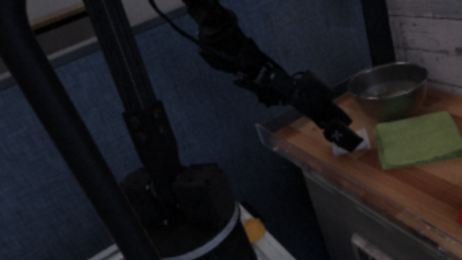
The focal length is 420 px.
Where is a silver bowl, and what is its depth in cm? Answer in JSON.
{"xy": [378, 91], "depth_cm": 70.1}
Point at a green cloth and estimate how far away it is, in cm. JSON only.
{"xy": [422, 130], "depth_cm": 56.6}
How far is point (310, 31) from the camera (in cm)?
76.7
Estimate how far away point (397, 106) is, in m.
0.60
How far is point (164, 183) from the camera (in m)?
0.35
